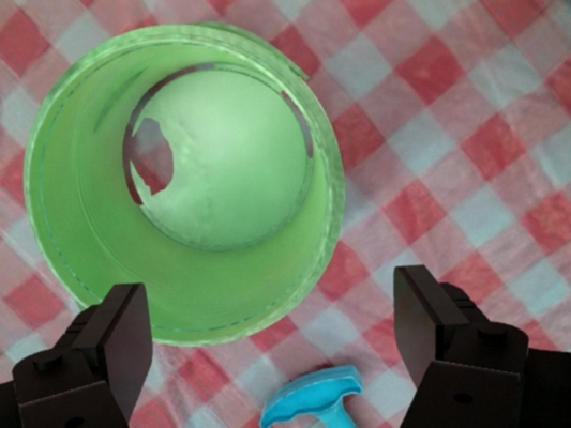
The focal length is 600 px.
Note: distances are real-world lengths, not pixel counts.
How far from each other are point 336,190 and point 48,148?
133 mm

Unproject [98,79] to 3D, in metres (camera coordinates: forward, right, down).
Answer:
(0.277, -0.087, -0.062)

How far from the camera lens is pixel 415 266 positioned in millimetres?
145

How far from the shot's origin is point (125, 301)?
134mm

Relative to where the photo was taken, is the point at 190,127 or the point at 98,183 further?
the point at 190,127

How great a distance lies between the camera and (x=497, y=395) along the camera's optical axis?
8.0 centimetres

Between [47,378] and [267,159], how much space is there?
0.284 m

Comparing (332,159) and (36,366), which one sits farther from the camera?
(332,159)

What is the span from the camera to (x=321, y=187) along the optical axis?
12.27 inches

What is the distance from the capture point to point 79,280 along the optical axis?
11.16 inches

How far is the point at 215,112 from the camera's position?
37.1 centimetres

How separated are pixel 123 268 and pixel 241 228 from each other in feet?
0.291

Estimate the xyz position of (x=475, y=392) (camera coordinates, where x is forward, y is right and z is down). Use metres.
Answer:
(0.081, 0.025, 0.024)

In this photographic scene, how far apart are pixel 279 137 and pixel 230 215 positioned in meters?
0.059

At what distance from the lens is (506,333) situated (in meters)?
0.105

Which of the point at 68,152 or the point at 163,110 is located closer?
the point at 68,152

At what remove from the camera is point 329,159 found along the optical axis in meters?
0.262
